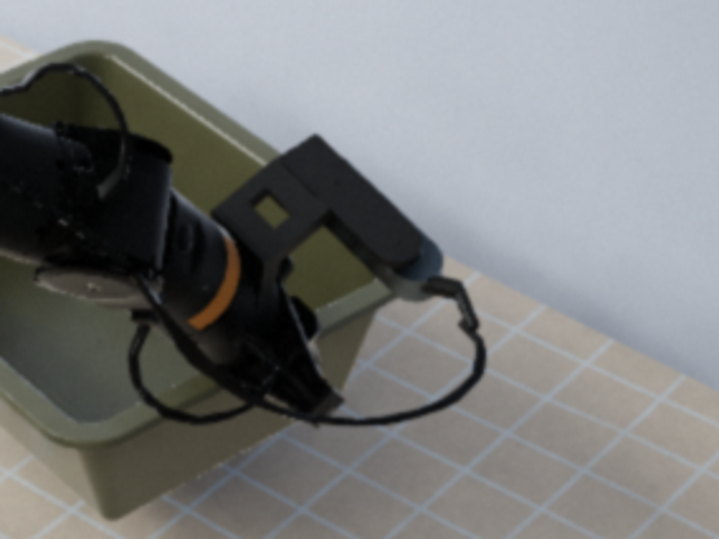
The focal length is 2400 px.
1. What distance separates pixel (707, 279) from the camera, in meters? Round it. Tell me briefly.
It's about 1.4 metres away.
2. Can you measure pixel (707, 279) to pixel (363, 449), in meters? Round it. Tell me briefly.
Around 0.2 metres.
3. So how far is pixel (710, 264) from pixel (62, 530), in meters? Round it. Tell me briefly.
About 0.4 metres, straight-line.
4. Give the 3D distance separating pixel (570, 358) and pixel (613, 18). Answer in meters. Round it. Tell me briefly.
I'd say 0.2 metres.
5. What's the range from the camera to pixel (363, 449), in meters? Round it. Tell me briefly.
Around 1.4 metres.
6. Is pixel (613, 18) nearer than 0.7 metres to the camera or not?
No.
